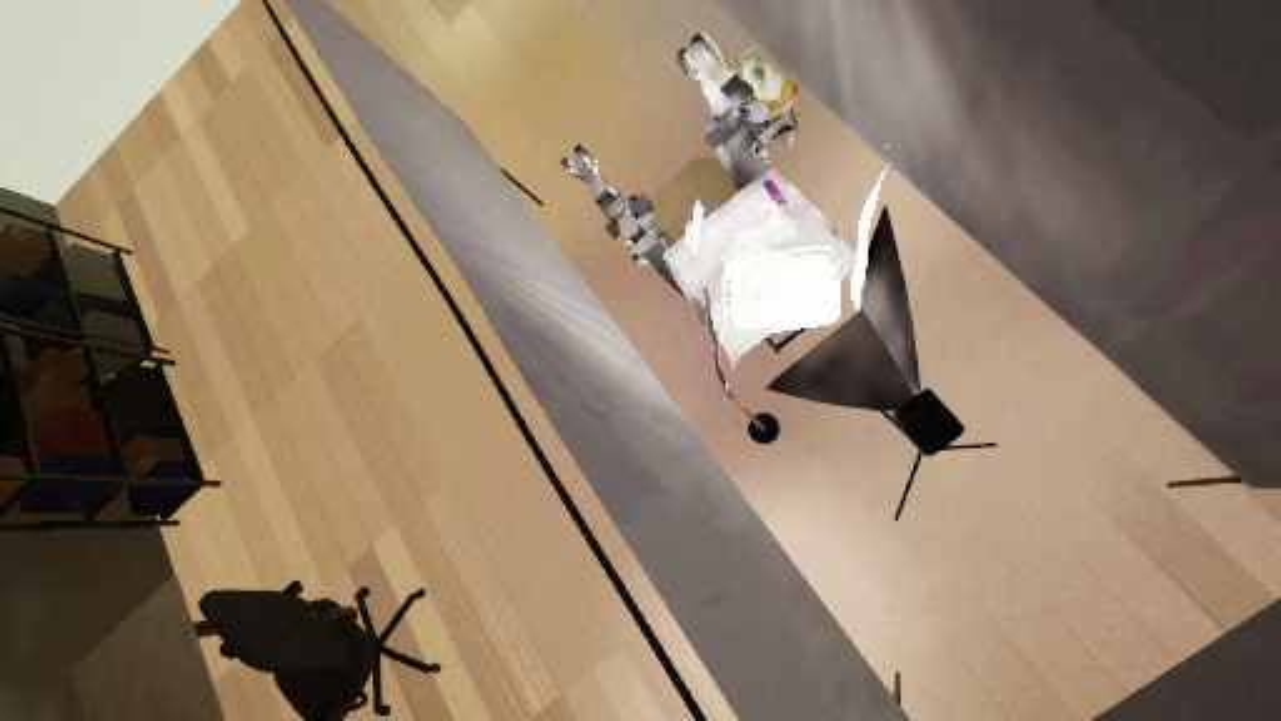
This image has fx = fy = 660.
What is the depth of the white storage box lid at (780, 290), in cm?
234.4
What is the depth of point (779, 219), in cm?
233.2
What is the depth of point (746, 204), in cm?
238.5
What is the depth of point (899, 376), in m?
1.895
